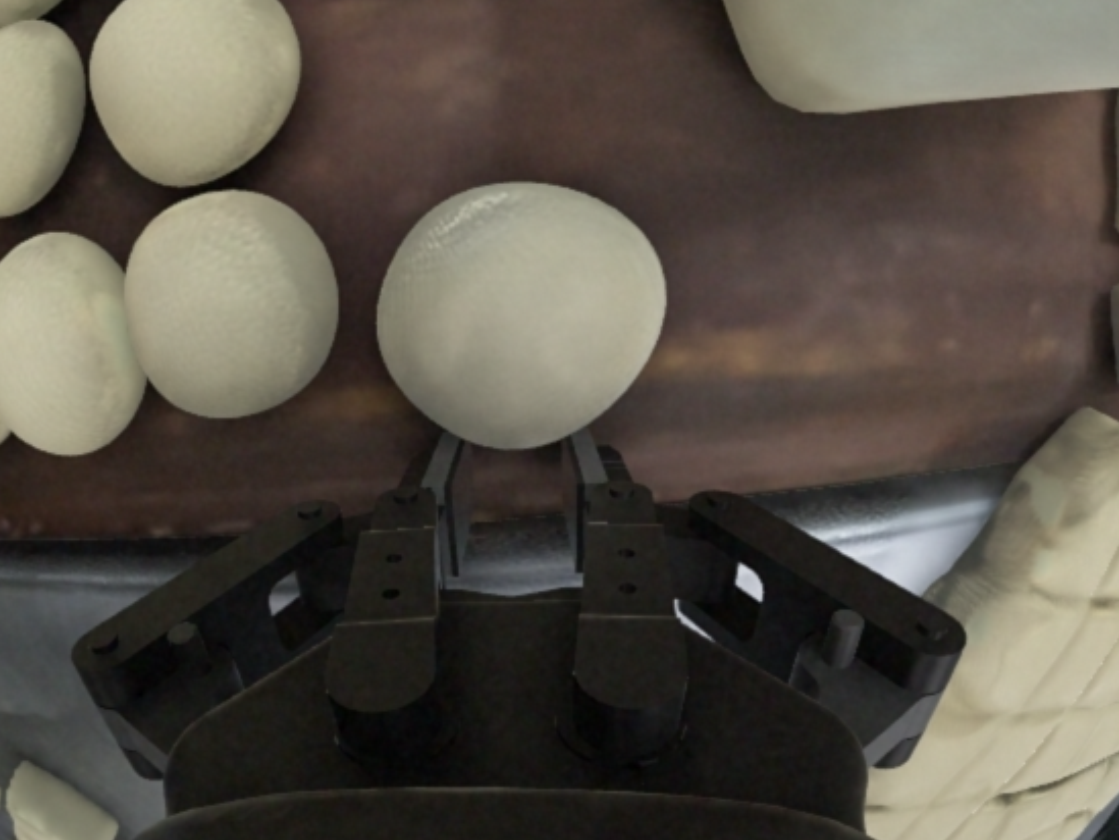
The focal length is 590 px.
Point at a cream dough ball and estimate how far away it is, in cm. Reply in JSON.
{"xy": [577, 323], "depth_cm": 11.7}
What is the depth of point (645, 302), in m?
0.126
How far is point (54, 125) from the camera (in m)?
0.111
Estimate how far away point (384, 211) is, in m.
0.143
